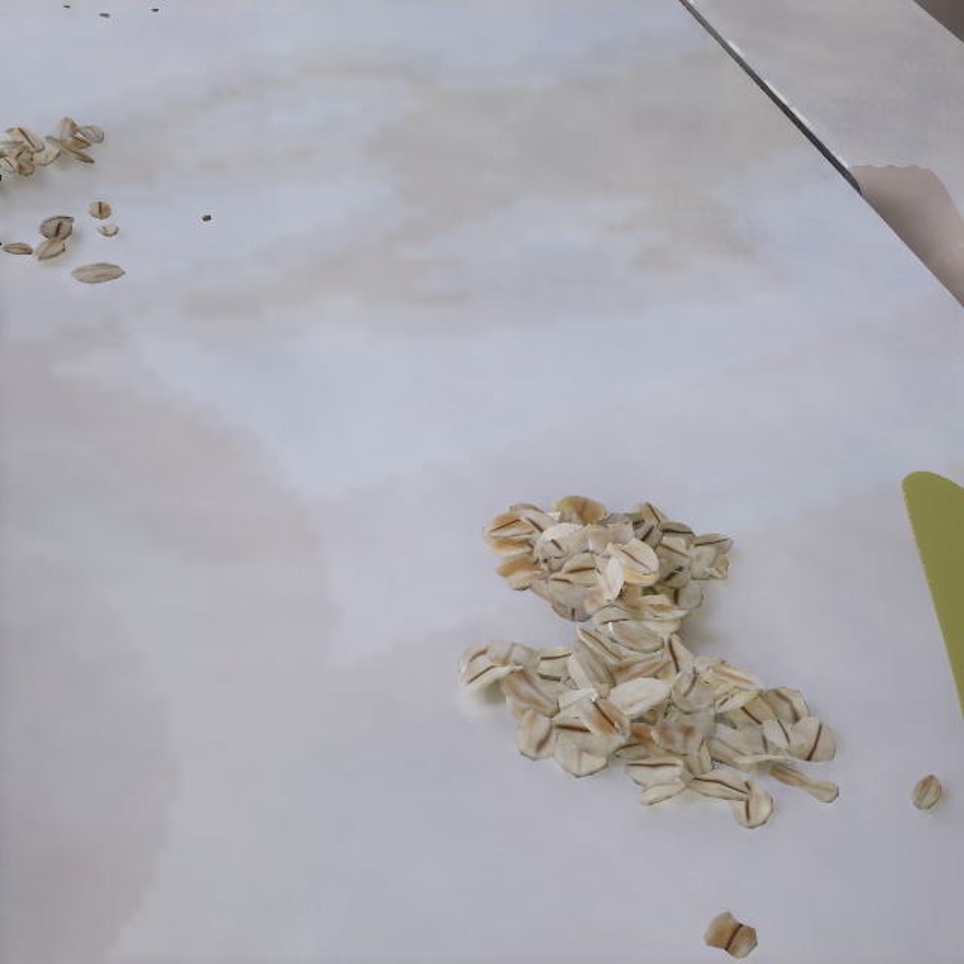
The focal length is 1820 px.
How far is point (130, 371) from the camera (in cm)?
30.3
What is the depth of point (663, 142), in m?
0.43
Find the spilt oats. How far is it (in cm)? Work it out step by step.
Position in the image: (621, 570)
Opposite edges: (501, 563), (658, 569)
Span in the image = sqrt((658 - 501)^2 + (569 - 563)^2) = 157 px
Real span: about 2.4 cm
Distance from the camera = focal length * real span / span in the image = 1820 * 2.4 / 157 = 27.8 cm
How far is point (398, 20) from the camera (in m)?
0.47
